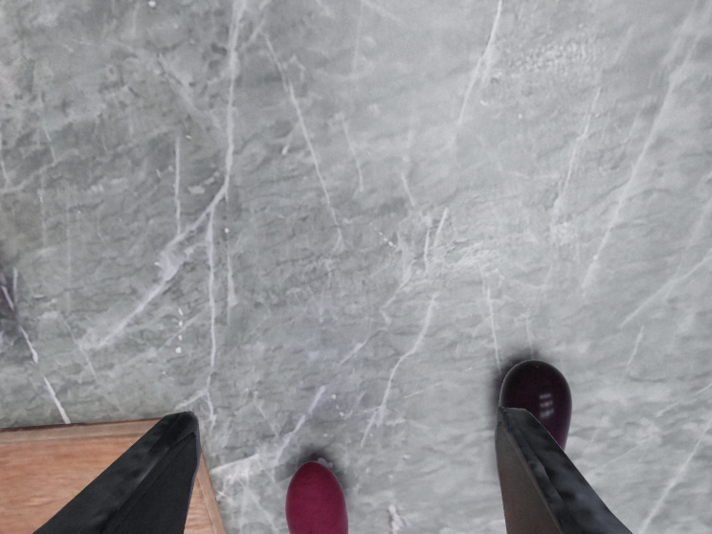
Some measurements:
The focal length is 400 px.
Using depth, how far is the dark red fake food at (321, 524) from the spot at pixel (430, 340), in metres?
Roughly 0.142 metres.
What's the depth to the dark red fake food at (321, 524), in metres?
I'd estimate 0.278 metres.
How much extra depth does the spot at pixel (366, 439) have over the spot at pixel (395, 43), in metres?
It's 0.097 metres farther away.
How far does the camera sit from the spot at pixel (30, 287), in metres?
0.274 metres from the camera.
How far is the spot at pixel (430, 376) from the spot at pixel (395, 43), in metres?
Best guess: 0.210 metres.
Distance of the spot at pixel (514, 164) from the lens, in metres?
The spot at pixel (514, 164) sits about 0.223 metres away.
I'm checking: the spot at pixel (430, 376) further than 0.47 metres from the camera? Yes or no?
no
